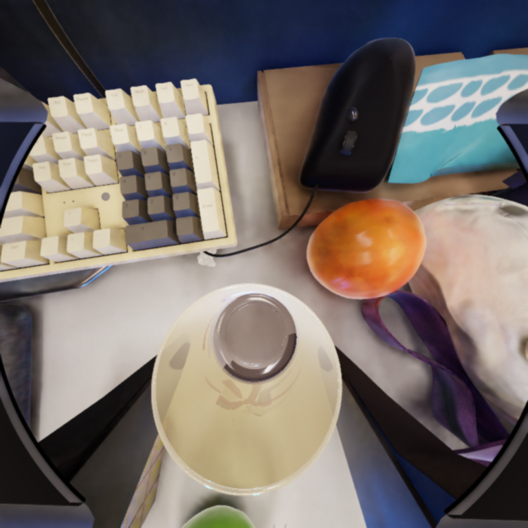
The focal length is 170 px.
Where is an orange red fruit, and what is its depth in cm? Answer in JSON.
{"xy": [349, 266], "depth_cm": 10.3}
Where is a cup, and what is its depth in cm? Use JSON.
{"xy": [260, 418], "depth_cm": 9.9}
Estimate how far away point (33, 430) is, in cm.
14.2
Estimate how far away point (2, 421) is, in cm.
0.9
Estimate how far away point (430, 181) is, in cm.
15.2
